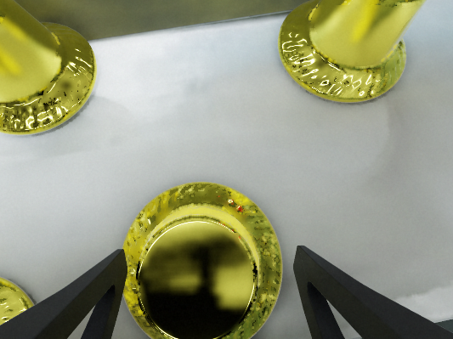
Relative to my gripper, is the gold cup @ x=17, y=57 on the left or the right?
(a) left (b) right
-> (a)
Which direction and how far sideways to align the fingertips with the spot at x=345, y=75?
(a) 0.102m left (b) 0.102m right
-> (b)
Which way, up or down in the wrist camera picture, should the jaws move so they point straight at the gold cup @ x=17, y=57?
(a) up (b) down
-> (a)
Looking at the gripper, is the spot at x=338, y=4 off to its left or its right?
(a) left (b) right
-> (b)
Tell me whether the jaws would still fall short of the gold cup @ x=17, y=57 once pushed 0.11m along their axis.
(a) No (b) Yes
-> (a)
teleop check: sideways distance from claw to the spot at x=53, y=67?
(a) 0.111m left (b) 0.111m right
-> (a)
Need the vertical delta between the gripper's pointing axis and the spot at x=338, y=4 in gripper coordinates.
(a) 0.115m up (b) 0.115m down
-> (a)
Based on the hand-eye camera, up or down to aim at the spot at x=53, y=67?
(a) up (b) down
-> (a)
